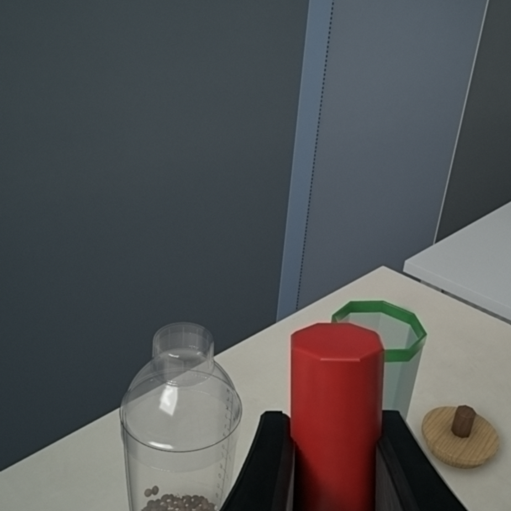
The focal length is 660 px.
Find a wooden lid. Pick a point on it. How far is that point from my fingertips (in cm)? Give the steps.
Where the fingertips would meet: at (330, 445), depth: about 14.5 cm
Wooden lid: at (444, 428), depth: about 71.3 cm
Forward = object depth - fingertip depth = 71.3 - 14.5 = 56.8 cm
Right of the fingertips: about 16.5 cm
Down from the fingertips: about 14.6 cm
Distance = sqrt(forward^2 + right^2 + down^2) = sqrt(56.8^2 + 16.5^2 + 14.6^2) = 60.9 cm
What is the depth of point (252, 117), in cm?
117.9
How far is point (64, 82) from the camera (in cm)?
92.6
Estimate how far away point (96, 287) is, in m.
1.107
